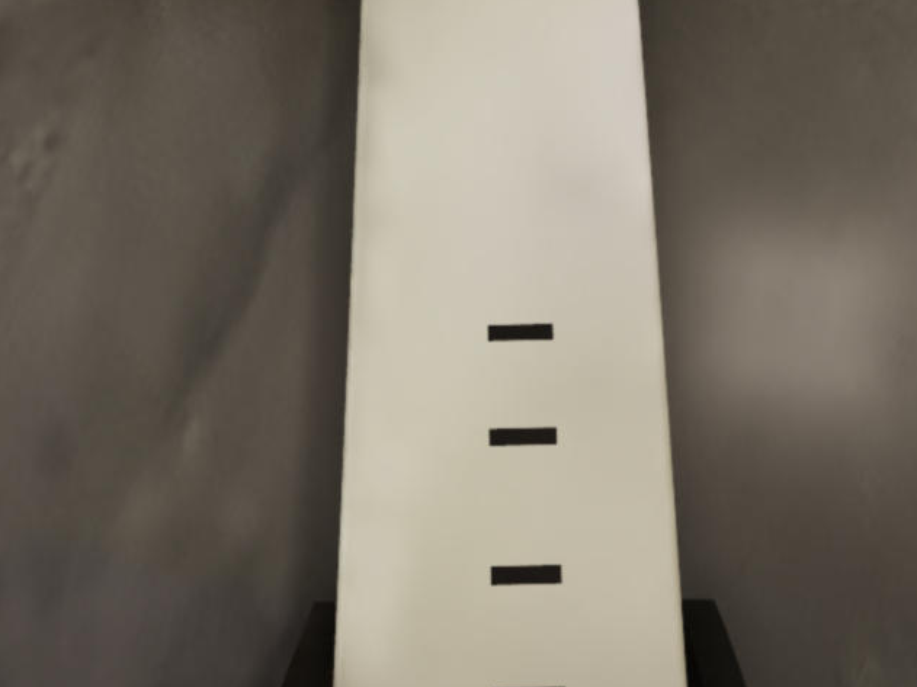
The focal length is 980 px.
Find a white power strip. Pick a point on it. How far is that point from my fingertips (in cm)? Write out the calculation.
Where the fingertips would meet: at (513, 661), depth ~ 13.5 cm
White power strip: at (542, 251), depth ~ 12.3 cm
Forward = object depth - fingertip depth = 12.3 - 13.5 = -1.2 cm
Right of the fingertips ~ 0.4 cm
Down from the fingertips ~ -5.7 cm
Total distance = sqrt(forward**2 + right**2 + down**2) = sqrt((-1.2)**2 + 0.4**2 + (-5.7)**2) = 5.8 cm
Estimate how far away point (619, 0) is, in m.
0.135
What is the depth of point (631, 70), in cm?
13.2
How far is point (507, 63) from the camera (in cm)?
13.2
